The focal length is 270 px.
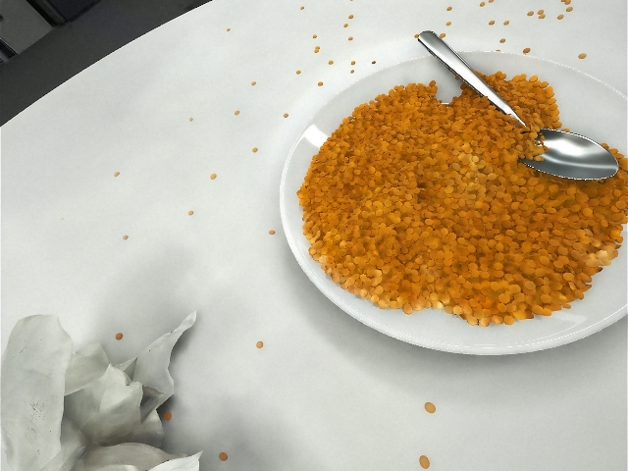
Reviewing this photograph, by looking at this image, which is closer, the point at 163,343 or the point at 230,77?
the point at 163,343

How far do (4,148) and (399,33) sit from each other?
43.8cm

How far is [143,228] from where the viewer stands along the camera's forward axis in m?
0.201

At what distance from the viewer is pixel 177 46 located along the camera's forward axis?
31.6 centimetres

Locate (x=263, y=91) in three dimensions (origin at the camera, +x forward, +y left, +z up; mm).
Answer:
(241, 46, 130)

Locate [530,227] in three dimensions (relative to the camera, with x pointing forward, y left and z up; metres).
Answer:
(0.126, -0.103, 0.004)

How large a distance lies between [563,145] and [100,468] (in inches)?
10.49

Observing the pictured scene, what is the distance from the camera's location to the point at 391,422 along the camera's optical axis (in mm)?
117

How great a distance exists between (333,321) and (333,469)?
0.061m

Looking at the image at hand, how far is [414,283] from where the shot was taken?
0.418ft

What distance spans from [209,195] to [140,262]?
0.066m

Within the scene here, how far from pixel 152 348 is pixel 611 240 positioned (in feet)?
0.776

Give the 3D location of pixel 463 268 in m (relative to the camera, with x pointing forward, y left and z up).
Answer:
(0.126, -0.070, -0.015)

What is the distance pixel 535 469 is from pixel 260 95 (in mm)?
287

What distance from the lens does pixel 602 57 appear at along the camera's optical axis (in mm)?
175

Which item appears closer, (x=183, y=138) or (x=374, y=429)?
(x=374, y=429)

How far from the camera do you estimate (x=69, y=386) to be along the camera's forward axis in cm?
13.4

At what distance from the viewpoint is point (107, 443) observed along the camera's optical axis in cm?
12.5

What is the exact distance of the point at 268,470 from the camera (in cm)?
12.0

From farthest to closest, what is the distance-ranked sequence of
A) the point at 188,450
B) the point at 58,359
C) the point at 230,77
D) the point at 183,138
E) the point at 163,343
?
the point at 230,77 > the point at 183,138 > the point at 163,343 > the point at 188,450 > the point at 58,359

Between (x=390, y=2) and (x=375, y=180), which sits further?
(x=390, y=2)

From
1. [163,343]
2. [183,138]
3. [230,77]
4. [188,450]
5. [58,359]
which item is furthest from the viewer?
[230,77]

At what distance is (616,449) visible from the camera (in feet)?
0.325
